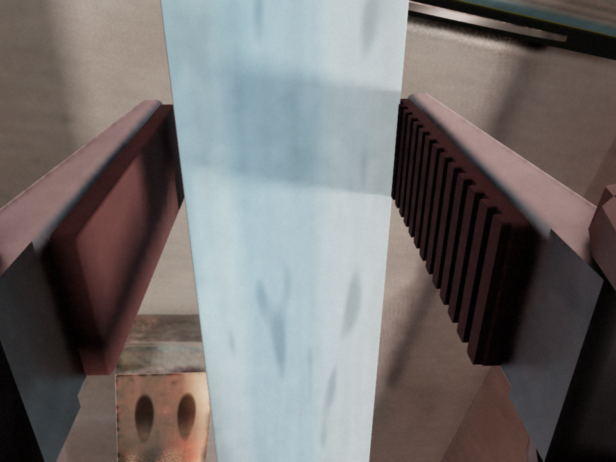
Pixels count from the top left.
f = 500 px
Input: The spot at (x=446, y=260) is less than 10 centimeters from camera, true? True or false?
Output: true
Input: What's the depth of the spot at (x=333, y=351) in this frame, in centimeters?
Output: ~12.3 centimeters
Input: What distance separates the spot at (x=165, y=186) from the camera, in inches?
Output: ~3.5 inches
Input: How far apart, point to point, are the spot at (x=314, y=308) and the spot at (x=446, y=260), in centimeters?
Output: ~5.0 centimeters
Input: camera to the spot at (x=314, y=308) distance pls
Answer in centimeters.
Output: ~11.6 centimeters
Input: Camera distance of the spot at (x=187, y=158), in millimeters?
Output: ~94 millimeters
